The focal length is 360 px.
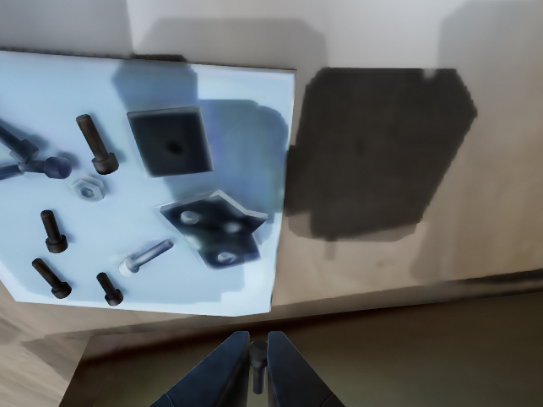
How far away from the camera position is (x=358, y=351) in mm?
151

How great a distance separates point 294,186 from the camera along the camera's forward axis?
120 mm

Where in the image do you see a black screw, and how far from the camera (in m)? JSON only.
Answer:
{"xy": [259, 368], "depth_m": 0.099}

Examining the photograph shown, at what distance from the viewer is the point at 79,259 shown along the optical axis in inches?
5.69

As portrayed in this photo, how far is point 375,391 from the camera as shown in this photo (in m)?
0.14

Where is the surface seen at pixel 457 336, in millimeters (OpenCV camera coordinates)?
(78, 56, 146)

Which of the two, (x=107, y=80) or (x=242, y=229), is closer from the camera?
(x=107, y=80)

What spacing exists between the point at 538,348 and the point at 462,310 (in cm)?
2.9

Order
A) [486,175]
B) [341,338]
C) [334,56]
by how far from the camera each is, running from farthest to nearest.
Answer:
1. [341,338]
2. [486,175]
3. [334,56]

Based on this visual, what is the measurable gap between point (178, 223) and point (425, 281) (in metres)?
0.11

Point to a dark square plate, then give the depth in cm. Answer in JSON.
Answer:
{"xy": [160, 132], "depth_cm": 10.2}

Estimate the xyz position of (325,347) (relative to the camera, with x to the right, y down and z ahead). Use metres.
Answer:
(0.024, 0.064, 0.156)

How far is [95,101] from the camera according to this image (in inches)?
3.93

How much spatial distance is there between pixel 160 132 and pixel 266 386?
11.2cm

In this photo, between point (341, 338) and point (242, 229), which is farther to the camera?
point (341, 338)

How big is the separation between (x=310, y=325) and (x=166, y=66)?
12.7cm

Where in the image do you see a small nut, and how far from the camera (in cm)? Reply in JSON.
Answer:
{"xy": [93, 196], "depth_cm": 11.8}

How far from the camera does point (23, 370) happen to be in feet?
0.72

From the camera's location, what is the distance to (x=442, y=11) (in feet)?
0.28

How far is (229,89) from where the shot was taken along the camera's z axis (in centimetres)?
9.6
